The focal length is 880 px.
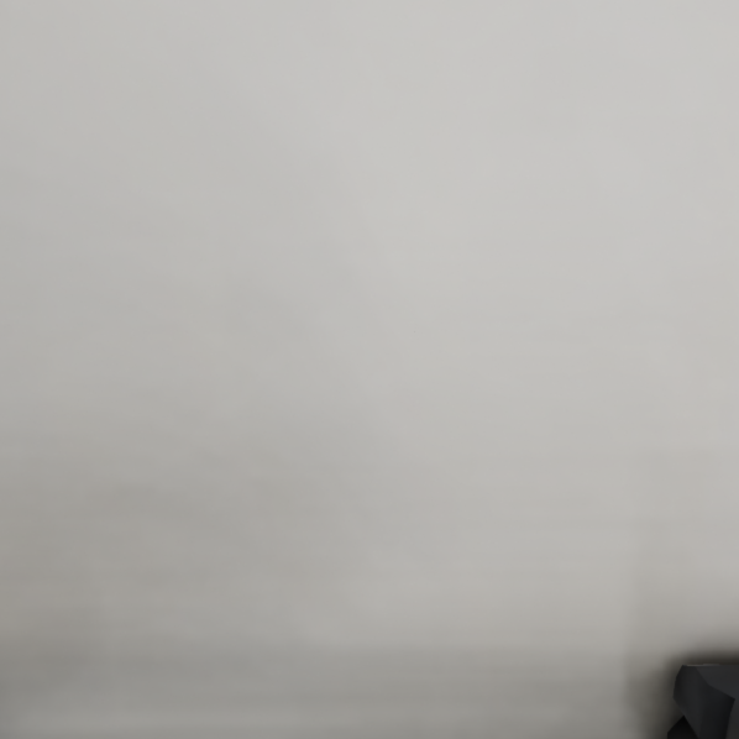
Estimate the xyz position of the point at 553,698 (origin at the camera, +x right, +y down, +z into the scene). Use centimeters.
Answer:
(2.0, 3.6, 9.9)

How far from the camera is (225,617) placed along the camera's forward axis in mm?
93

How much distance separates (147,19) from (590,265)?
46 mm

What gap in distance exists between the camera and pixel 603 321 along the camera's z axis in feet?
0.285

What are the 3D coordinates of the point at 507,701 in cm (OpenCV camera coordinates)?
(1.5, 3.6, 9.8)

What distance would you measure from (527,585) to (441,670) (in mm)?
13

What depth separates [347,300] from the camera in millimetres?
84

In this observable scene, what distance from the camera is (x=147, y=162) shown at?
7.9cm

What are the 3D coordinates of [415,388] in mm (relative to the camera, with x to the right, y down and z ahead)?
(4, 2, 87)

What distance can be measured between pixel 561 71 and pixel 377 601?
2.18 inches

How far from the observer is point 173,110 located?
0.078 metres

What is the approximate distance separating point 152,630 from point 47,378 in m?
0.030

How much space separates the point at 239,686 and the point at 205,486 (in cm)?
2.4

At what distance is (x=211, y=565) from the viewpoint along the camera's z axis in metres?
0.091

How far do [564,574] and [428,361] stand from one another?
2.8 cm

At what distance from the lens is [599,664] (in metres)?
0.098

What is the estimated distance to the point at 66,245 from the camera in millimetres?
81

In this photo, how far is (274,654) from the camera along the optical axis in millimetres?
95
